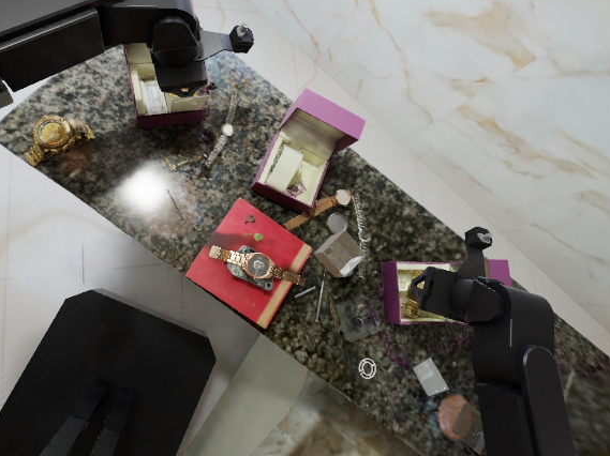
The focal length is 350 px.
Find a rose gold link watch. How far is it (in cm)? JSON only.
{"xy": [267, 270], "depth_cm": 57.3}
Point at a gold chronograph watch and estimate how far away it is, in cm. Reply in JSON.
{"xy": [72, 130], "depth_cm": 52.7}
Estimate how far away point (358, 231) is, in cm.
68.7
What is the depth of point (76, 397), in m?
1.23
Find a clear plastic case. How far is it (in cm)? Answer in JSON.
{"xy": [343, 256], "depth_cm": 66.5}
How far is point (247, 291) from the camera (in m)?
0.58
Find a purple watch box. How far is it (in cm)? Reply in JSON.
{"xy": [337, 126], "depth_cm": 54.1}
